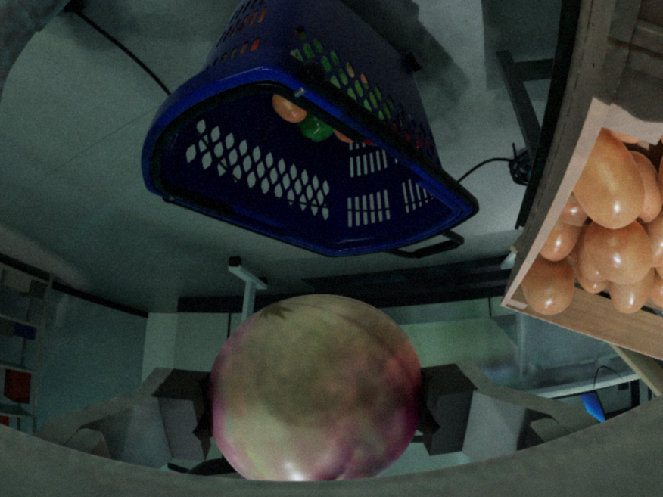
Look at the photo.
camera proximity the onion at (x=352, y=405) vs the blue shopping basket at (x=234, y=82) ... The onion
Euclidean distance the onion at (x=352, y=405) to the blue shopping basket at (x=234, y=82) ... 30 centimetres
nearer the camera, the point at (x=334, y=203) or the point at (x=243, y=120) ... The point at (x=243, y=120)
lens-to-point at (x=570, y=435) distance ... 4 centimetres
